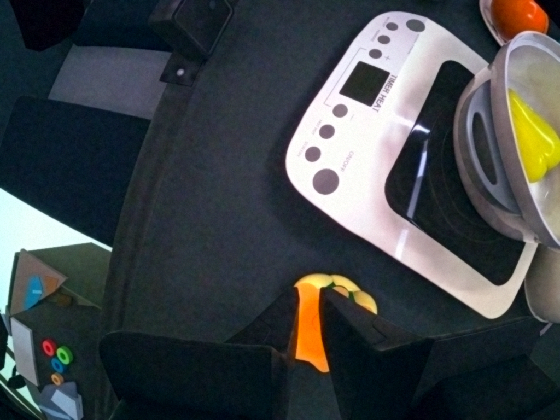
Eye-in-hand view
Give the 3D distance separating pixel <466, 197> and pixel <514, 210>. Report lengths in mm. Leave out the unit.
51
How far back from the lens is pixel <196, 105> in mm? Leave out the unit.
173
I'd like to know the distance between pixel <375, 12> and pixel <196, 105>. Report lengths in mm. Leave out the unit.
158
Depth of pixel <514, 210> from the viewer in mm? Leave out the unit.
87
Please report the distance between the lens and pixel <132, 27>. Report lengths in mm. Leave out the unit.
326
